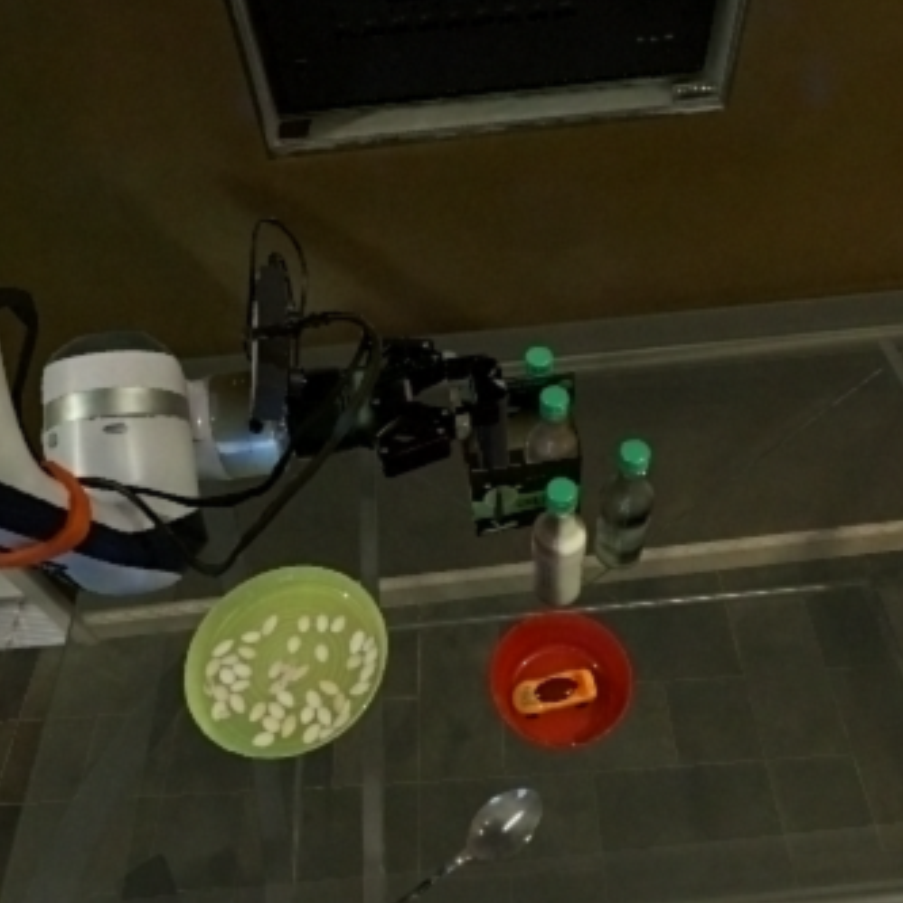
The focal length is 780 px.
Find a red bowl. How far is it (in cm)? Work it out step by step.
Location: (551, 644)
Edge pixels: (491, 680), (631, 680)
Size in the image = 631 - 491 = 140 px
Physical size: about 12.0 cm
Distance = focal length * physical size / size in the image = 780 * 12.0 / 140 = 66.9 cm
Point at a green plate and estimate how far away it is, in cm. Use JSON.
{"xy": [258, 600], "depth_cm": 77.0}
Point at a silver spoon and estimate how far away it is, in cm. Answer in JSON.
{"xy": [489, 844], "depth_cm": 62.9}
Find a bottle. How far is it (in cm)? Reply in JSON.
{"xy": [557, 587], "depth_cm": 72.0}
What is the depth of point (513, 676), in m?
0.710
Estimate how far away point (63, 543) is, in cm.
42.6
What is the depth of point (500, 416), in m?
0.661
